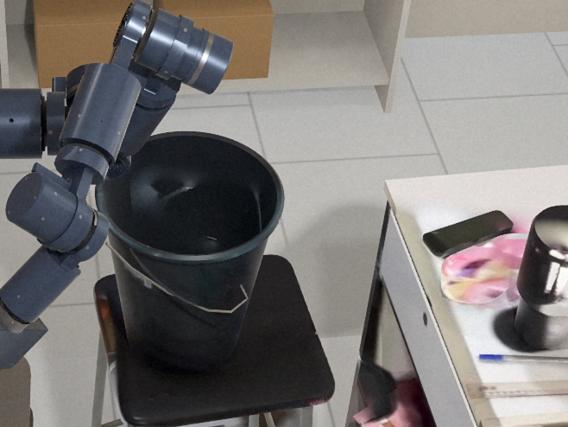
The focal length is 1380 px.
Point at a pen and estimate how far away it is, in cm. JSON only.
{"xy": [539, 360], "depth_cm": 201.7}
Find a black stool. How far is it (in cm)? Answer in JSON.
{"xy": [261, 355], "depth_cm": 239.5}
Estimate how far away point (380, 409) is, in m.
2.511
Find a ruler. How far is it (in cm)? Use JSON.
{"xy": [558, 389], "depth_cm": 198.3}
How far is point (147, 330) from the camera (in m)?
2.274
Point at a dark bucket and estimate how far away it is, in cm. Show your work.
Pixel: (189, 220)
Edge pixels: (134, 353), (212, 134)
Size in the image = sqrt((212 - 134)^2 + (353 - 134)^2) = 232 px
Real size ≈ 39.7 cm
Distance = focal length * real size / size in the image = 1380 * 39.7 / 232 = 236.1 cm
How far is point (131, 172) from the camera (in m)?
2.285
